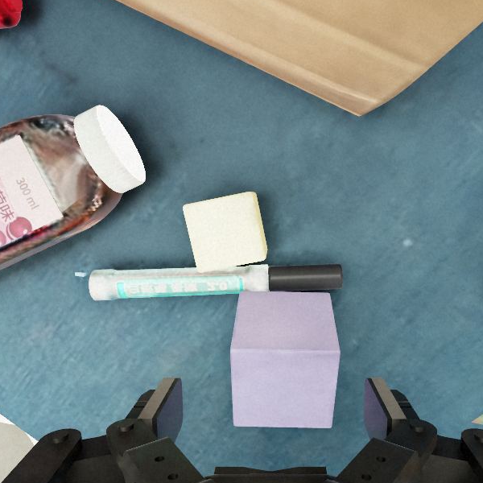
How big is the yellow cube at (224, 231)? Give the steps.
Physical size ≈ 3.8 cm
Opposite edges: (190, 239), (262, 224)
Size in pixels = √((262 − 190)² + (239 − 224)²) = 74 px
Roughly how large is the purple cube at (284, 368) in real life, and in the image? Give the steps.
Physical size ≈ 6.9 cm
Opposite edges: (283, 427), (286, 292)
Size in pixels = √((286 − 283)² + (427 − 292)²) = 135 px
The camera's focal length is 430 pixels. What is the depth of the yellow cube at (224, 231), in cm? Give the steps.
Distance = focal length × physical size / size in pixels = 430 × 3.8 / 74 = 22.1 cm
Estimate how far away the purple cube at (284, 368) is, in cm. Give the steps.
Distance = focal length × physical size / size in pixels = 430 × 6.9 / 135 = 22.0 cm
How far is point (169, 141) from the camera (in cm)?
24.0
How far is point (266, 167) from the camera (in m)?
0.24
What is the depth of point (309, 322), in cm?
21.3
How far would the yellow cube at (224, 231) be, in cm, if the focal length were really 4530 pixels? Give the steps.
Distance = focal length × physical size / size in pixels = 4530 × 3.8 / 74 = 232.6 cm
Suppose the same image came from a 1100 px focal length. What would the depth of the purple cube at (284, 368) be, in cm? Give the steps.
Distance = focal length × physical size / size in pixels = 1100 × 6.9 / 135 = 56.2 cm
